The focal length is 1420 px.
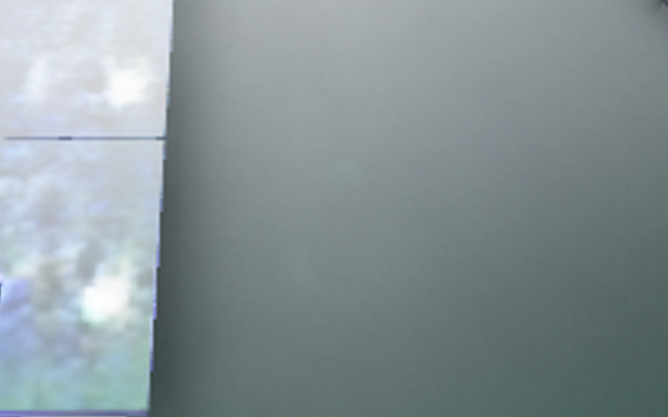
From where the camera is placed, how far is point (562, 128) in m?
0.19

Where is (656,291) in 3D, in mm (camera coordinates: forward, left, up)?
(163, -36, -10)

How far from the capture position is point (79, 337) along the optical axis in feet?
0.43

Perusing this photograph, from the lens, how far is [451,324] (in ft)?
0.52

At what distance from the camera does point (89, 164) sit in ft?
0.51

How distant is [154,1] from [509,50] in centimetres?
5.2

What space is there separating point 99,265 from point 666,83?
9.3cm

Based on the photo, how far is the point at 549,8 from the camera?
0.21 m

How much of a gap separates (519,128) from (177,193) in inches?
1.83

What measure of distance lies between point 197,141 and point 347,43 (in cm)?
3.2

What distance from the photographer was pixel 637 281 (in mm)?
164

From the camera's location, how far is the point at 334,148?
0.603ft

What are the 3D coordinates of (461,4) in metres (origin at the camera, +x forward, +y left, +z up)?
(0.215, -0.019, 0.030)

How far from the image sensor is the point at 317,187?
6.96 inches

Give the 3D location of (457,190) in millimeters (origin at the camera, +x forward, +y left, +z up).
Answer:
(177, -15, 2)

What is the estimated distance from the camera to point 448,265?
165 mm
